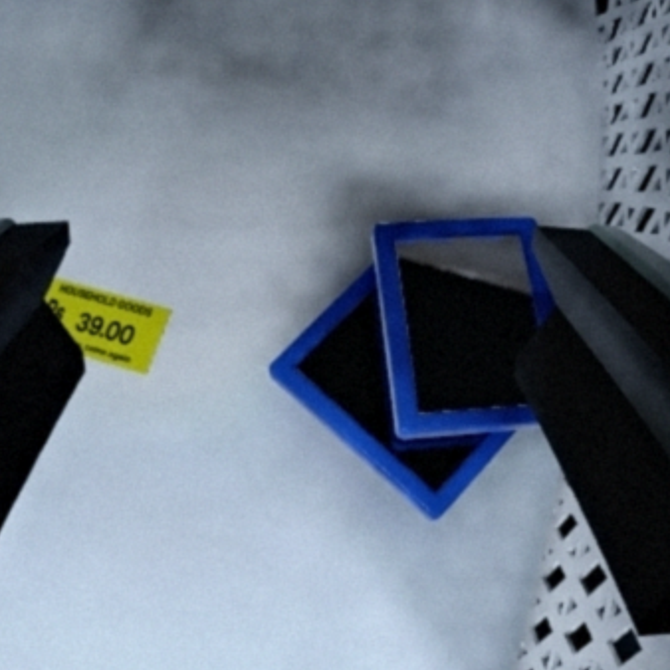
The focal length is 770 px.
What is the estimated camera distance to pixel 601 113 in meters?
0.21

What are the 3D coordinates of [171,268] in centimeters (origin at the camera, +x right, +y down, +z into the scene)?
(-4.2, -1.7, 19.3)

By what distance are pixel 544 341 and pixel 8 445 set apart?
0.07 metres

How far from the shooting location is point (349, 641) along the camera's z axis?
0.524 feet

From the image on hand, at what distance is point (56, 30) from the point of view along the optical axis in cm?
22.7

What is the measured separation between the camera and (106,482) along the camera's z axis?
0.565 ft

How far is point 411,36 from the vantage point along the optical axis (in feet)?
0.74

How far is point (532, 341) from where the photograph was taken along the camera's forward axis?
0.10 meters

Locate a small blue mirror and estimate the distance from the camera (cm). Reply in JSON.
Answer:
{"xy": [337, 347], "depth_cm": 18.1}

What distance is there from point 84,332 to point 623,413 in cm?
14.5

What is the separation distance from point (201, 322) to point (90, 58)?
0.328ft

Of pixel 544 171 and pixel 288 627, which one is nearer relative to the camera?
pixel 288 627

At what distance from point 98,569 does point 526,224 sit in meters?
0.13

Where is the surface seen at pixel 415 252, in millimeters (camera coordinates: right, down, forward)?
(19, -20, 183)

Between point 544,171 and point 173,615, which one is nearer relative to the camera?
point 173,615

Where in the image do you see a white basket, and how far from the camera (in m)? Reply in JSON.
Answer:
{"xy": [260, 64], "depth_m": 0.219}

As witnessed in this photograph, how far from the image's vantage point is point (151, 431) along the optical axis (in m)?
0.18

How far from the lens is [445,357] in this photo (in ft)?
0.57

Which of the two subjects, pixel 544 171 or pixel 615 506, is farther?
pixel 544 171
